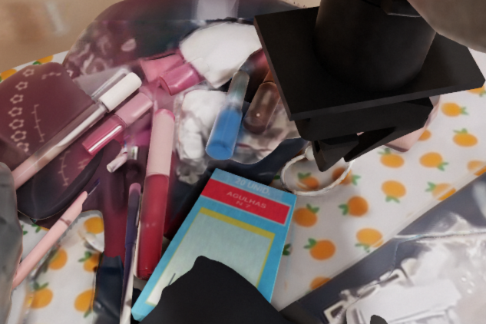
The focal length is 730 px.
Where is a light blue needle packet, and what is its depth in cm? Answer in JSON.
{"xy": [235, 227], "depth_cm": 50.2}
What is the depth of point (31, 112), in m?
0.57
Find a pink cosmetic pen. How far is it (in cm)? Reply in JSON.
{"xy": [51, 236], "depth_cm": 52.2}
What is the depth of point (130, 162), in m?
0.55
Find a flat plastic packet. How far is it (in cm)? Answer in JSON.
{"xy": [475, 213], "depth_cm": 51.7}
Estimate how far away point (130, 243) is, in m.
0.50
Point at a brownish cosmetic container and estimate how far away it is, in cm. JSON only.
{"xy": [266, 110], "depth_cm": 54.3}
